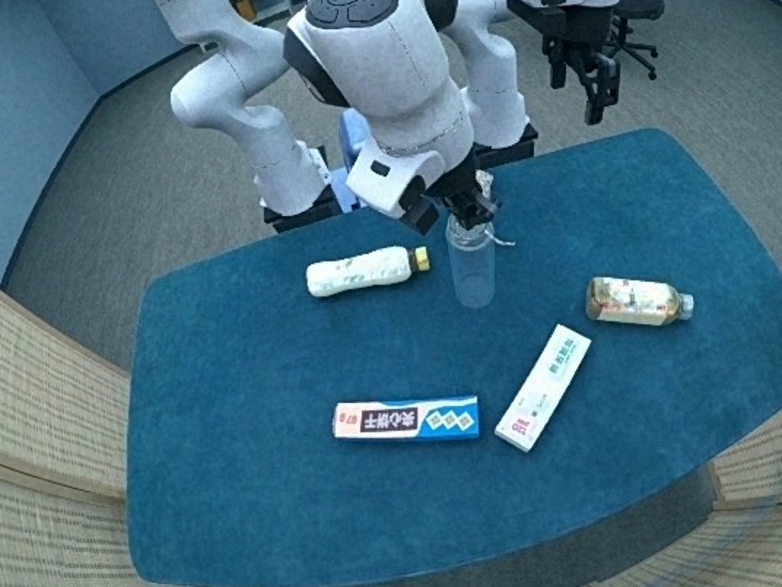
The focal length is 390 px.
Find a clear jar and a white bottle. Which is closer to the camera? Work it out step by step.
Clear jar: pixel (470, 286), depth ≈ 59.0 cm
White bottle: pixel (369, 273), depth ≈ 67.9 cm
Compare the depths: 59.0 < 67.9
Closer to the camera: clear jar
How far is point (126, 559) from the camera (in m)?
0.591
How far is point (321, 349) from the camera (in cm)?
67.0
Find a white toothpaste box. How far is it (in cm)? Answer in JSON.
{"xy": [572, 351], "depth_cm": 52.4}
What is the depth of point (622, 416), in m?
0.480
